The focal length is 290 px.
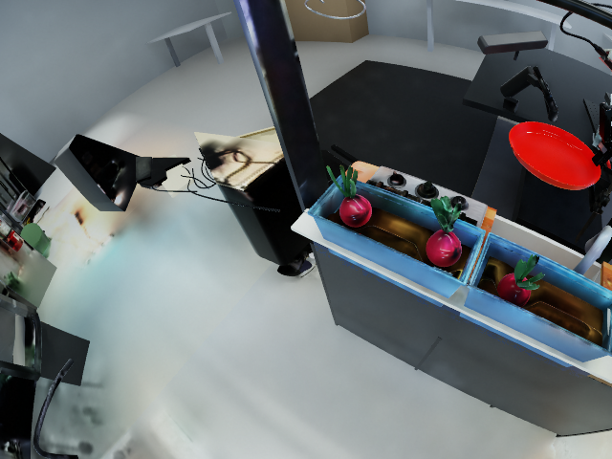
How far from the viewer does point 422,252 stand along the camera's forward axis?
425 mm

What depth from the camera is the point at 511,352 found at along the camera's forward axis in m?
0.44

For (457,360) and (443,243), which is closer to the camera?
(443,243)

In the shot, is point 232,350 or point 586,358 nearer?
point 586,358

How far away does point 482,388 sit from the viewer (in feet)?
2.15

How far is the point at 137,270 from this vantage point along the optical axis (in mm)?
1442

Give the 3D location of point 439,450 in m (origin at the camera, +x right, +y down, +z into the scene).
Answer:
(0.447, 0.742, 0.697)

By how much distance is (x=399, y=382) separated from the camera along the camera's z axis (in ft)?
2.91

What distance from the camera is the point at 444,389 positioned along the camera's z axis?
2.720ft

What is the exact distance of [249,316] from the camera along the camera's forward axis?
3.815 feet

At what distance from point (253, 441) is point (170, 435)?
1.197ft

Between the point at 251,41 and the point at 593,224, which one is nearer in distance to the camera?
the point at 251,41

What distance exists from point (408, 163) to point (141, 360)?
1.74 metres

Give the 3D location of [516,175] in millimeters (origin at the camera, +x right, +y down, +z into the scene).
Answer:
(1220, -313, 1344)

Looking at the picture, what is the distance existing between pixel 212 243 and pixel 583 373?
1537mm

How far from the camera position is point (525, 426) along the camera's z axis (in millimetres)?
648

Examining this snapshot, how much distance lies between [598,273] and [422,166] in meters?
1.17
